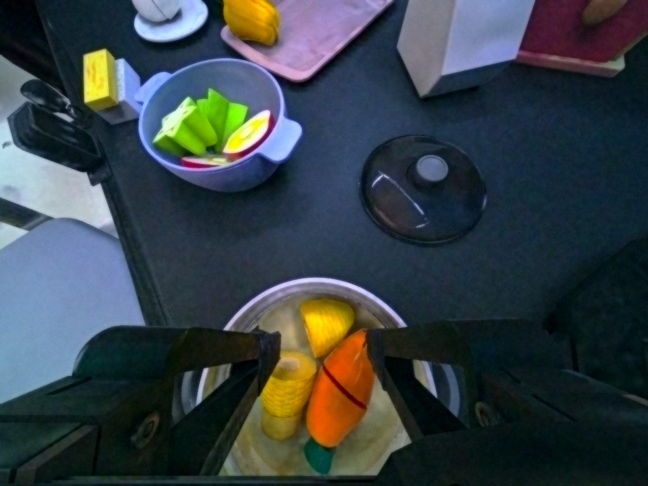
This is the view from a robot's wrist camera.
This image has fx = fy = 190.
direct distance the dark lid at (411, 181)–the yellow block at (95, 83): 34.2cm
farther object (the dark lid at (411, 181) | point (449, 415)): the dark lid at (411, 181)
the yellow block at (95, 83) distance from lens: 20.3cm
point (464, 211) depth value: 17.1cm
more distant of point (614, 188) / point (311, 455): point (614, 188)
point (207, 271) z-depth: 17.6cm
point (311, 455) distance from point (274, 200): 19.0cm
